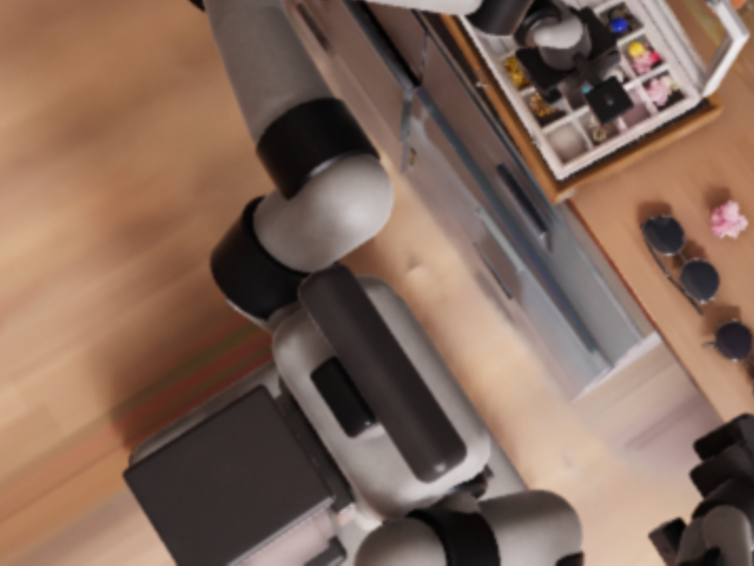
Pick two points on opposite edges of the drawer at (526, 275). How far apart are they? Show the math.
Actual span ~ 47.7 cm
Opposite edges: (411, 106), (596, 379)
Span in pixels = sqrt((596 - 411)**2 + (379 - 106)**2) = 330 px
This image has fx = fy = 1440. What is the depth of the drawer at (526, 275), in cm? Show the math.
Depth = focal length * actual span / span in pixels = 1440 * 47.7 / 330 = 208.1 cm
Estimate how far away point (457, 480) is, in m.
1.194
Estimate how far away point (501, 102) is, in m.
1.739
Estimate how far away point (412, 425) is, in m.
1.047
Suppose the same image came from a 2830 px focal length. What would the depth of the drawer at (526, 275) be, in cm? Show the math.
Depth = focal length * actual span / span in pixels = 2830 * 47.7 / 330 = 409.1 cm
